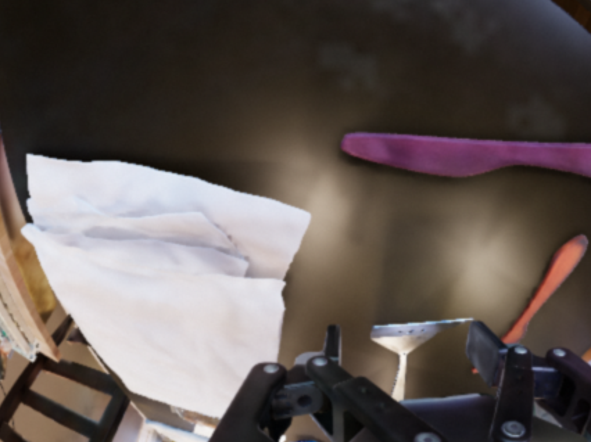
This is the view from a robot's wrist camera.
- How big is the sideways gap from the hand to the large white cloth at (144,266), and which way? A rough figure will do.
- Left by 17 cm
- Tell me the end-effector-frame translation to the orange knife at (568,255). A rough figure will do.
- Right by 12 cm, then up by 4 cm, then forward by 2 cm
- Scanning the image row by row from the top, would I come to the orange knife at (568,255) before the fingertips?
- Yes
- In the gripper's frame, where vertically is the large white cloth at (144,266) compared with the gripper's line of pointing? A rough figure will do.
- Up by 4 cm
